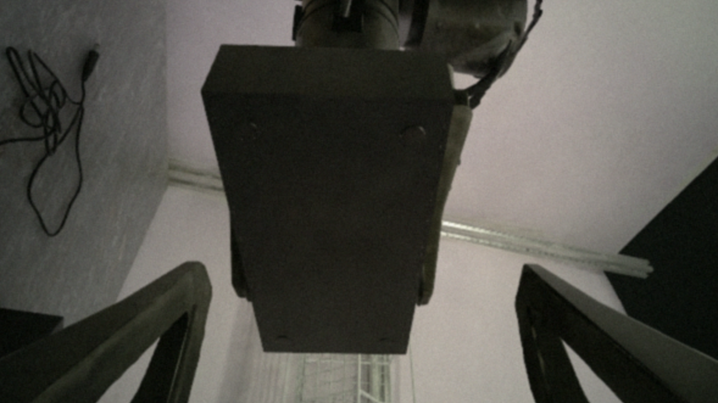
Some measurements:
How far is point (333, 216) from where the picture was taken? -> 16.0 cm
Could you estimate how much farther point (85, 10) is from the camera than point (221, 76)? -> 27.8 cm
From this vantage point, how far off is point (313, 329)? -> 21.1 cm
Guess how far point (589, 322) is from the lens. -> 9.9 cm
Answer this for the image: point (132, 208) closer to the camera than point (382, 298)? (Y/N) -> N
